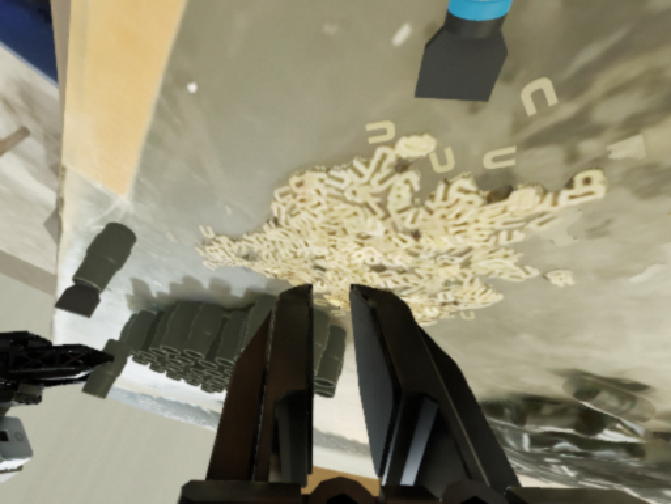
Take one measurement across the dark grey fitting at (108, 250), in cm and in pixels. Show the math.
True span ~ 5.0 cm
Edge pixels: (88, 283), (125, 225)
Span in pixels = sqrt((125 - 88)**2 + (283 - 225)**2) = 69 px
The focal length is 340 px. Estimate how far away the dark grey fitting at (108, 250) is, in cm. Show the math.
Distance from the camera = focal length * true span / span in pixels = 340 * 5.0 / 69 = 24.6 cm
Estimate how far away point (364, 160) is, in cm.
14.8
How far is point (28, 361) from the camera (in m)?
0.291
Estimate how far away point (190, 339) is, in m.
0.316
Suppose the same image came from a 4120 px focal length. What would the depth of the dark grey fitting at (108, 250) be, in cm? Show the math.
Distance from the camera = focal length * true span / span in pixels = 4120 * 5.0 / 69 = 298.6 cm
